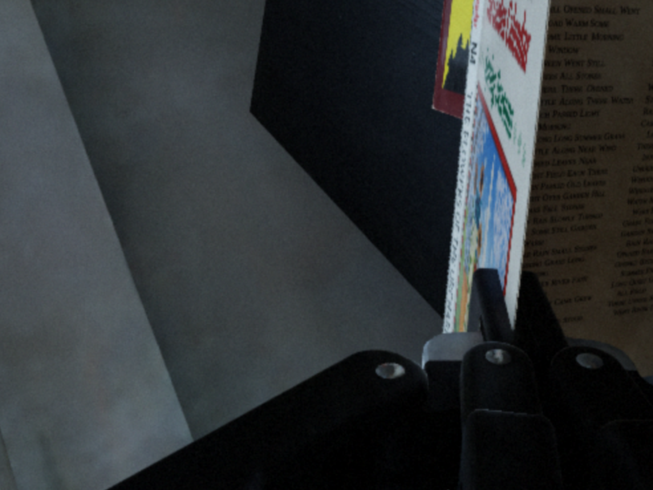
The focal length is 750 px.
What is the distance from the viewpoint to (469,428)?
0.098m

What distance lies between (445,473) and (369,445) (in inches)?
0.55

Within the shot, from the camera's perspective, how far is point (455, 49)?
468 mm

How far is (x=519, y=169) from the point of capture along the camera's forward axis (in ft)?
0.446

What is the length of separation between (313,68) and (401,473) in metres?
0.586

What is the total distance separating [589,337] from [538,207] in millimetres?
70

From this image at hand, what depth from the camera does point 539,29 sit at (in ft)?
0.393

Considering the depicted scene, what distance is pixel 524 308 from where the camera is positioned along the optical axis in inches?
5.66

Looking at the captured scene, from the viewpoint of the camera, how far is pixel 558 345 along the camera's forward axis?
130 millimetres

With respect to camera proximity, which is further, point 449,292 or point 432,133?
point 432,133

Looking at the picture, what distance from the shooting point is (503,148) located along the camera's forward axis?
16.2 centimetres

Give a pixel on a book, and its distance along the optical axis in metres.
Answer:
(612,79), 0.262 metres

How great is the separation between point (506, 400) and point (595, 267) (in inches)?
7.95

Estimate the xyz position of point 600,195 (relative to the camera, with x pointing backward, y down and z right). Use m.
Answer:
(-0.281, -0.019, 0.107)

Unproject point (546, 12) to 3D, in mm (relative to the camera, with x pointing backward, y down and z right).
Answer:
(-113, -36, 34)

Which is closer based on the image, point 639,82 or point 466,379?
point 466,379

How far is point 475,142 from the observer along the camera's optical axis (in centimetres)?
23.0

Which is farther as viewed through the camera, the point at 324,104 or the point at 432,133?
the point at 324,104
